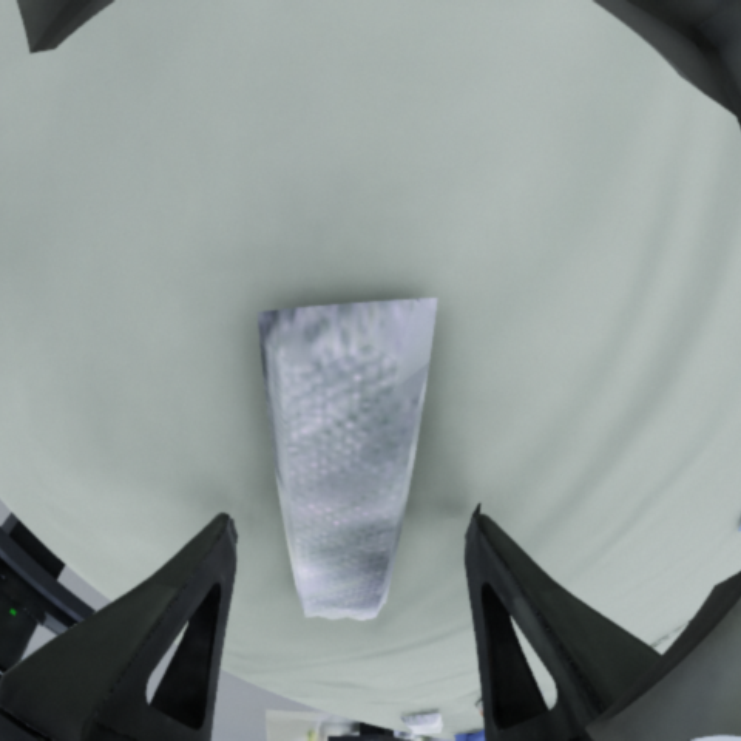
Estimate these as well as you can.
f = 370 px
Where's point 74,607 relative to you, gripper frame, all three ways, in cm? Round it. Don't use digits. Twenty centimetres left, then fourteen centimetres down, then one centimetre forward
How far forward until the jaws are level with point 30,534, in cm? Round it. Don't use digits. Three centimetres
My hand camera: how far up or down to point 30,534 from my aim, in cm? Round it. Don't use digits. Ten centimetres down
